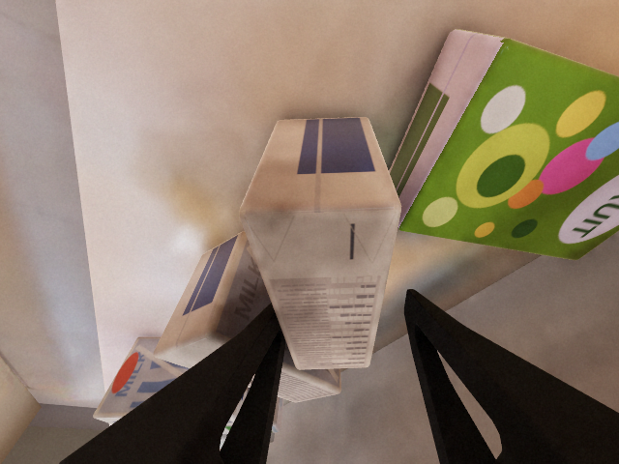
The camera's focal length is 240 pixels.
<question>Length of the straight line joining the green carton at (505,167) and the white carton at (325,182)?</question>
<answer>about 6.1 cm</answer>
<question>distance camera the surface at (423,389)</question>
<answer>about 8.7 cm</answer>
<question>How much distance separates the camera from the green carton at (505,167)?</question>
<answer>about 7.4 cm</answer>
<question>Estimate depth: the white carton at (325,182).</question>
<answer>about 6.3 cm</answer>
